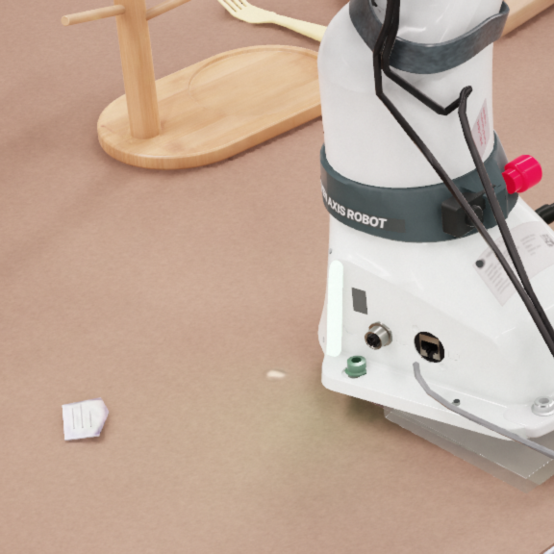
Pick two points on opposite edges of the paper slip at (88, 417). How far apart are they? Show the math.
True size ≈ 3.0 cm
Edge pixels: (63, 421), (107, 415)
Apparent size = √((107 − 63)² + (421 − 415)²) = 44 px
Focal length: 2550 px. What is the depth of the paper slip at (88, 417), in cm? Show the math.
Depth = focal length × true size ÷ apparent size = 2550 × 3.0 ÷ 44 = 173.9 cm
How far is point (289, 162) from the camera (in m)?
2.007
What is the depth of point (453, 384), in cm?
164.9
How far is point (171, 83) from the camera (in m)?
2.113
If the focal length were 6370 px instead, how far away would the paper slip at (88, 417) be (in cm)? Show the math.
Depth = focal length × true size ÷ apparent size = 6370 × 3.0 ÷ 44 = 434.3 cm
